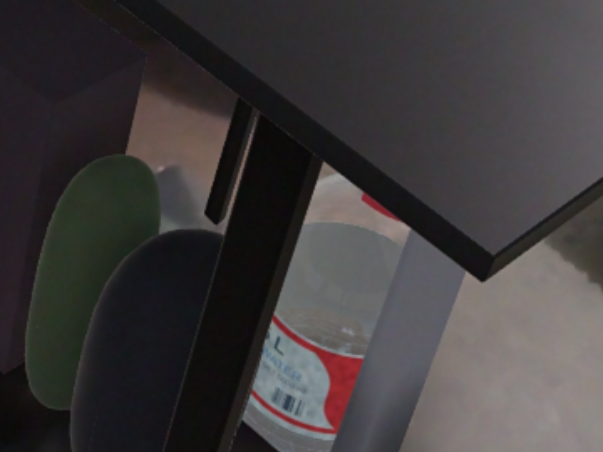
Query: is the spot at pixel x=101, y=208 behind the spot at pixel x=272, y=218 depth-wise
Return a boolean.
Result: True
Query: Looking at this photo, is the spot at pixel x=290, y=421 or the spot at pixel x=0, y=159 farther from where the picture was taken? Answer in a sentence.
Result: The spot at pixel x=290, y=421 is further away.
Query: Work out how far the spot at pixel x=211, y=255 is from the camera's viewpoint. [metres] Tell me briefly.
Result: About 1.26 metres from the camera.
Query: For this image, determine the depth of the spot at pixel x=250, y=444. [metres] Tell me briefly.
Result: About 1.48 metres from the camera.
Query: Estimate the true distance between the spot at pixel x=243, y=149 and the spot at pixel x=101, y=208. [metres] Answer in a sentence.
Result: The distance is about 0.59 metres.
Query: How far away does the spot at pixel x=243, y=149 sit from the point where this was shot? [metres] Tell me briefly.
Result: Roughly 1.87 metres from the viewpoint.
